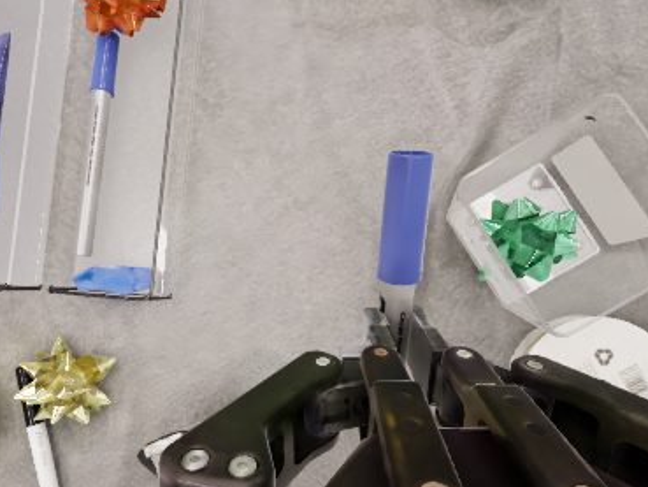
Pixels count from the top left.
required lateral move for the clear container at [610, 162]: Right.
the clear container at [610, 162] ahead of fingertips along the tool axis: 9.6 cm.
